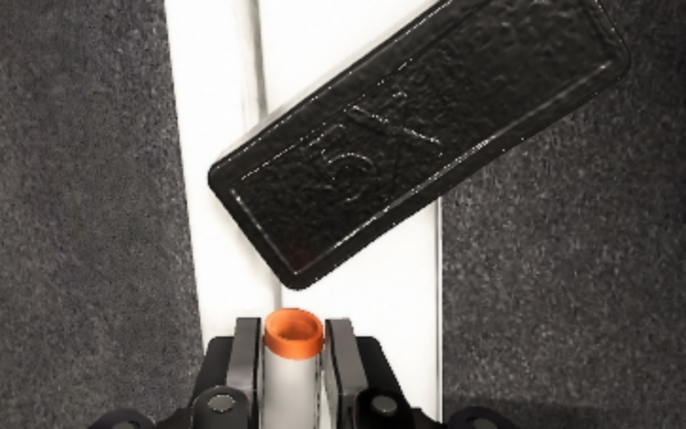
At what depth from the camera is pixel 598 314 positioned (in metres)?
1.027

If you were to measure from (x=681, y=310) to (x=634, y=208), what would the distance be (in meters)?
0.191

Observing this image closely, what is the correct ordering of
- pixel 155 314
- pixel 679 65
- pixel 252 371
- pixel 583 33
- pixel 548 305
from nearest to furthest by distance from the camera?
pixel 252 371
pixel 583 33
pixel 679 65
pixel 548 305
pixel 155 314

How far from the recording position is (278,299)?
9.92 inches

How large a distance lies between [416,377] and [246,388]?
12.6cm

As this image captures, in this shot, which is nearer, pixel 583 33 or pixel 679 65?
pixel 583 33

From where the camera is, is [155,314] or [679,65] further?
[155,314]

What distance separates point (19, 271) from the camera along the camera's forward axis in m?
1.200

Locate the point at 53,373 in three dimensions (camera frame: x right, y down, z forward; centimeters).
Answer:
(-69.4, 38.1, 126.6)

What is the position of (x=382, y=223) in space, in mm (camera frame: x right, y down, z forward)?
(11, 3, 176)

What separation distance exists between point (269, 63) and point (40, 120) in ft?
3.530

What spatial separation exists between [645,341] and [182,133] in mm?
1029

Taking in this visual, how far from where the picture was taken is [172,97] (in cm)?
102.7

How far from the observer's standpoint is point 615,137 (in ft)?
3.082

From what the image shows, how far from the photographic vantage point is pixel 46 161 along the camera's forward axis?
43.67 inches

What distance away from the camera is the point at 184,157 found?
202mm

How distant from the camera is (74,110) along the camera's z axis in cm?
106.6
